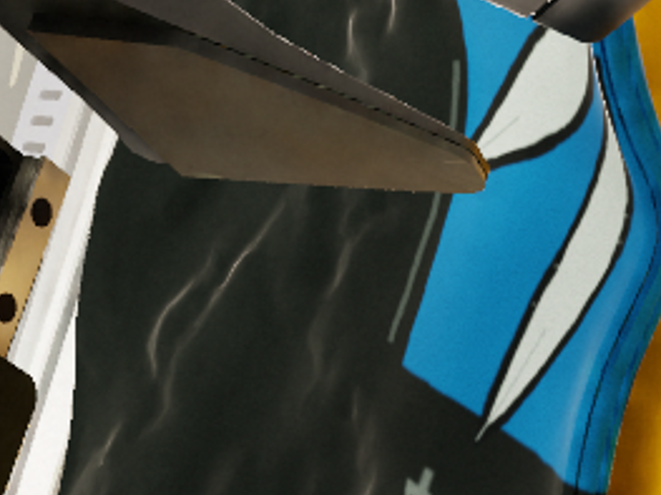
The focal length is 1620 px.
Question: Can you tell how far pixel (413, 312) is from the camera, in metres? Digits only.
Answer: 0.419

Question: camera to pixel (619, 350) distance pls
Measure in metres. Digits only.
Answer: 0.343

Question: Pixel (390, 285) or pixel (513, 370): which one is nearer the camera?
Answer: pixel (513, 370)

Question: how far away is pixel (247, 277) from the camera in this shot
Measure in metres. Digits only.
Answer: 0.484

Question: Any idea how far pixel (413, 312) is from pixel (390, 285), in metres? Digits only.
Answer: 0.017

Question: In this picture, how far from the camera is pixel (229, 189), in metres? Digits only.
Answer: 0.512

